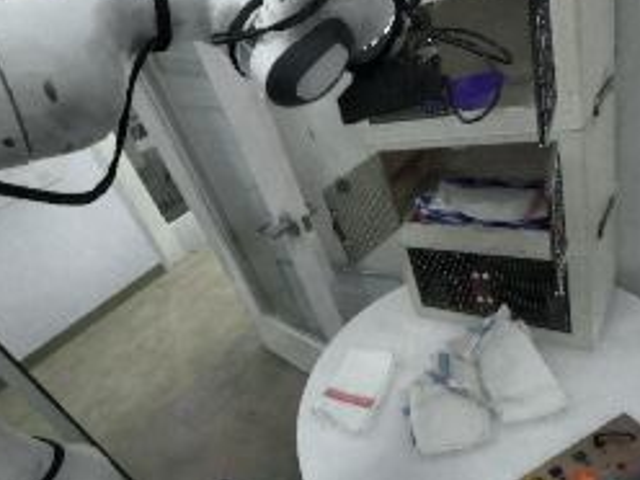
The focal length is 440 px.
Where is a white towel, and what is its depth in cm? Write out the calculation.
Location: (509, 347)
Edges: (487, 387), (539, 352)
Size in pixels = sqrt((539 - 487)^2 + (387 - 352)^2) = 63 px
Physical size ≈ 13.4 cm
Distance from the camera = focal length * physical size / size in pixels = 440 * 13.4 / 63 = 93.6 cm
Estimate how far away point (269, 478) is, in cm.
183.0
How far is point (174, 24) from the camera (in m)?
0.446
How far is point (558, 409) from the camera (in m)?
0.894
